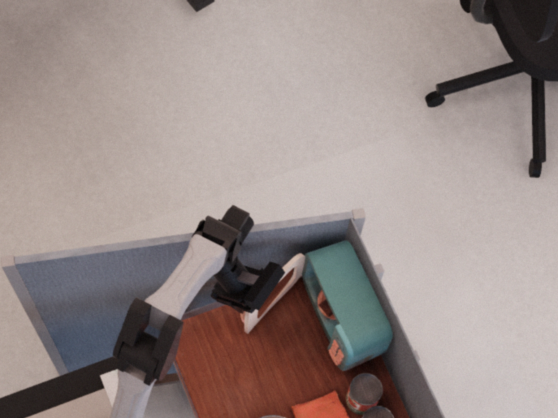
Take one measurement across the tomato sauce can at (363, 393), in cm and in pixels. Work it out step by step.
Real size ≈ 6.4 cm
Opposite edges: (349, 386), (378, 401)
Size in the image = √((378 - 349)² + (401 - 386)²) = 33 px
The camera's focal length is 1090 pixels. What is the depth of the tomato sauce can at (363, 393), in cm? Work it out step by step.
Depth = focal length × real size / size in the image = 1090 × 6.4 / 33 = 211.4 cm
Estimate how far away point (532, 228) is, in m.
3.181
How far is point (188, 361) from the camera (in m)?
2.215
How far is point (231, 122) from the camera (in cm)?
320.7
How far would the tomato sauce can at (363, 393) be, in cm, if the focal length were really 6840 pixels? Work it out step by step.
Depth = focal length × real size / size in the image = 6840 × 6.4 / 33 = 1326.5 cm
